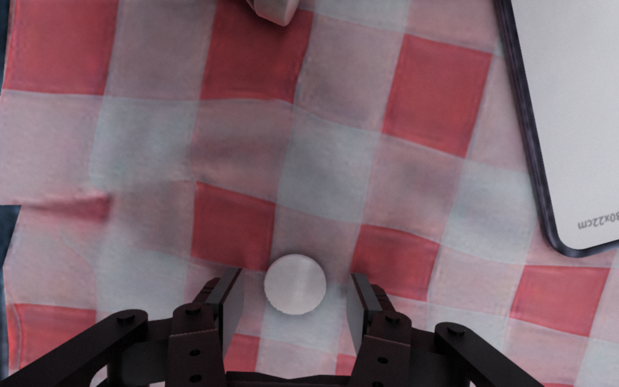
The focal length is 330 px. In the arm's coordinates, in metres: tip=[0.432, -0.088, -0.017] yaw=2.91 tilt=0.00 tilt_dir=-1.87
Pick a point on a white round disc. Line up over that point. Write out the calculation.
White round disc: pixel (305, 292)
Going straight down, the gripper lands at: (296, 287)
Error right in the image ≈ 0.005 m
Error up in the image ≈ -0.002 m
Image right, in the arm's axes = (cos(yaw), sin(yaw)) = (cos(2.91), sin(2.91)) = (-0.973, 0.230)
Image up, in the arm's axes = (-sin(yaw), cos(yaw)) = (-0.230, -0.973)
Move = error right × image right + error up × image up = 0.005 × (-0.973, 0.230) + (-0.002) × (-0.230, -0.973) = (-0.004, 0.003) m
Goal = tip + move = (0.432, -0.088) + (-0.004, 0.003) = (0.428, -0.085) m
Distance to move = √((-0.004)² + 0.003²) = 0.005 m
Lined up already (within 0.02 m)? 0.005 < 0.02, so yes
